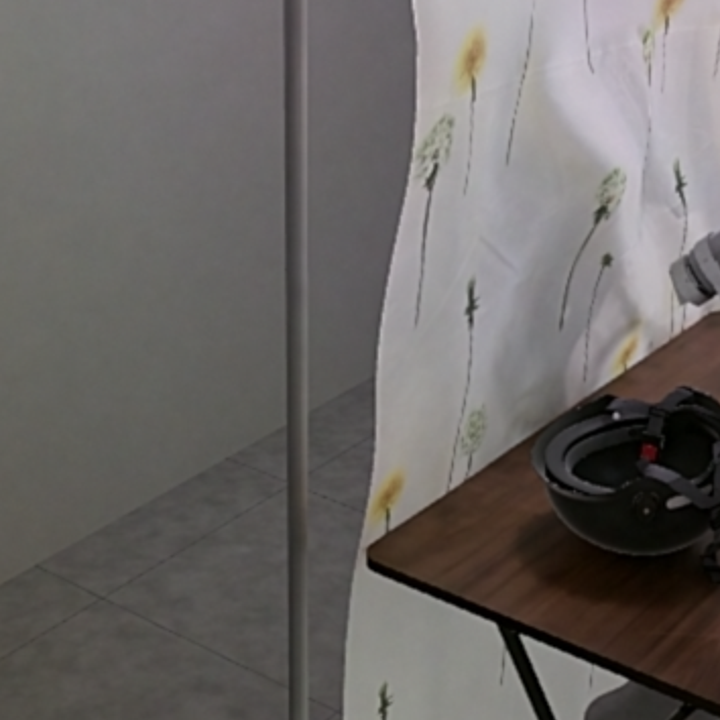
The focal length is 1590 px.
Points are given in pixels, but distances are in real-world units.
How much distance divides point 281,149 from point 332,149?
0.190 m

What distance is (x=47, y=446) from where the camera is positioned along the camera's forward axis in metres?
3.228

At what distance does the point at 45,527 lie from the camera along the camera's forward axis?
328.6cm

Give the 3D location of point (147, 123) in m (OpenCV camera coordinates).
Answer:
(-0.426, -0.473, 3.217)

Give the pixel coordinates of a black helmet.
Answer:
(603, 474)

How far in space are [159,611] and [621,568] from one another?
142.6 cm

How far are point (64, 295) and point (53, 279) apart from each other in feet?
0.156

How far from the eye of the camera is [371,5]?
12.175ft

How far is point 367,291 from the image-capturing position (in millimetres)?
4014

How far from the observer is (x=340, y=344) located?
3982 millimetres

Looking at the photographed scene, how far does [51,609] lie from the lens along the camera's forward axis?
123.73 inches

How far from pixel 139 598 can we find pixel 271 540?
345 mm

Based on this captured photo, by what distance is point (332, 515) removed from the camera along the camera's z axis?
3.490m

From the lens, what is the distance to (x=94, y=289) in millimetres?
3219

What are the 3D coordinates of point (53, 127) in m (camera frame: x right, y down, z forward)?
(-0.575, -0.436, 3.016)
